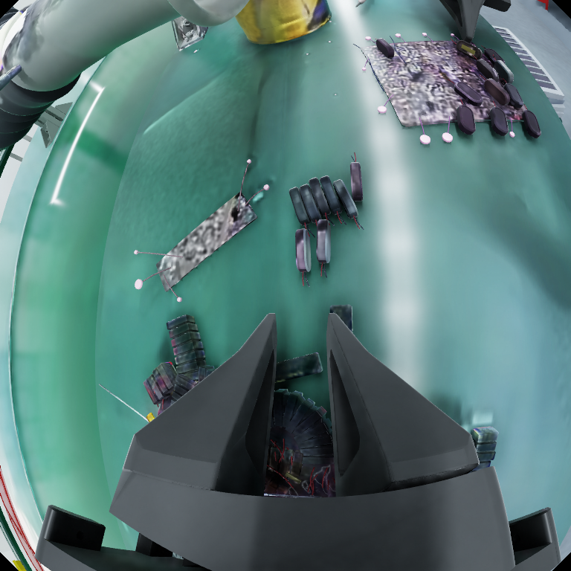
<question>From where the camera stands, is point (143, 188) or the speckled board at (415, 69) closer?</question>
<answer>speckled board at (415, 69)</answer>
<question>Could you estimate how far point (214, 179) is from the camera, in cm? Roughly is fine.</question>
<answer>17</answer>
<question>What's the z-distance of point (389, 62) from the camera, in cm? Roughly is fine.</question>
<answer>14</answer>
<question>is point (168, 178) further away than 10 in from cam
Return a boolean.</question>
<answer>False</answer>
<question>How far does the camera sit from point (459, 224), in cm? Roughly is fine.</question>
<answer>11</answer>
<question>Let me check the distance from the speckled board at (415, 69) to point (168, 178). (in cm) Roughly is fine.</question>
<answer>20</answer>
